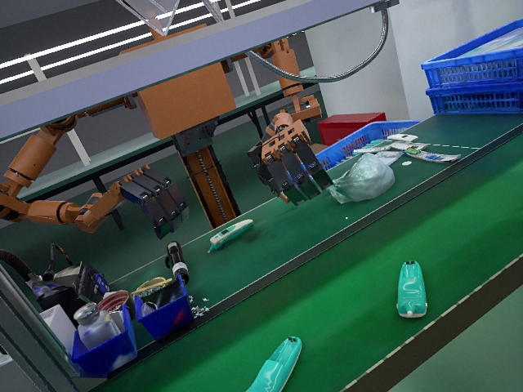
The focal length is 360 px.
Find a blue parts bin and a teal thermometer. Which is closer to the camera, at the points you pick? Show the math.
Blue parts bin: at (155, 322), depth ≈ 69.6 cm
Teal thermometer: at (407, 295), depth ≈ 57.0 cm
Depths: 57.0 < 69.6
Closer: teal thermometer
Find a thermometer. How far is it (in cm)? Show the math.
Position in the image: (279, 375)
Opposite edges: (266, 361), (289, 376)
Apparent span = √((289 - 266)² + (376 - 361)²) = 27 px
True span ≈ 3.9 cm
Depth = focal length × true span / apparent span = 360 × 3.9 / 27 = 52.0 cm
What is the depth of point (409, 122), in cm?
164.5
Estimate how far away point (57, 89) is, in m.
0.269
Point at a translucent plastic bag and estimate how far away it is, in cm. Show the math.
Position in the image: (367, 185)
Opposite edges: (339, 201), (385, 164)
Apparent span = √((385 - 339)² + (201 - 164)²) = 59 px
True span ≈ 16.3 cm
Depth = focal length × true span / apparent span = 360 × 16.3 / 59 = 99.5 cm
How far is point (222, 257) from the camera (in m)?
0.926
